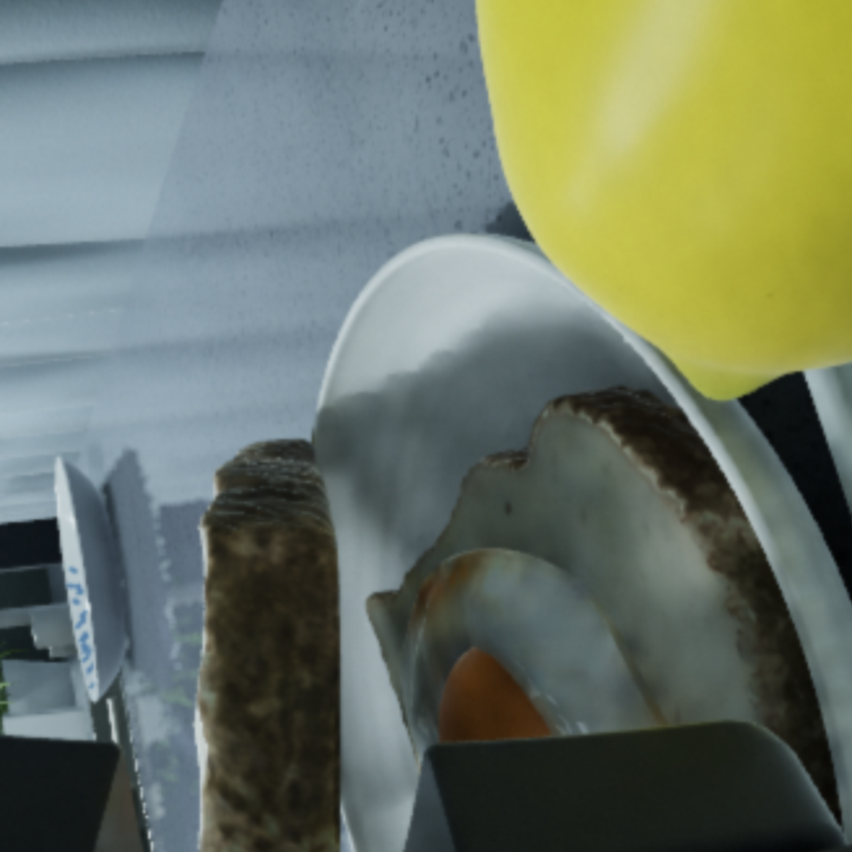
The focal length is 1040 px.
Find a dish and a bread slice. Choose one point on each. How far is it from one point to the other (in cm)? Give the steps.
Dish: pixel (107, 624), depth ≈ 88.1 cm
Bread slice: pixel (240, 715), depth ≈ 12.0 cm
Difference across the image ≈ 29.7 cm
Depth difference = 88.1 - 12.0 = 76.1 cm
Total distance = sqrt(difference across the image^2 + depth difference^2) = sqrt(29.7^2 + 76.1^2) = 81.7 cm
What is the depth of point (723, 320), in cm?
8.2
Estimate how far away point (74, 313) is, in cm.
74.8
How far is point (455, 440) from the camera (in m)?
0.230
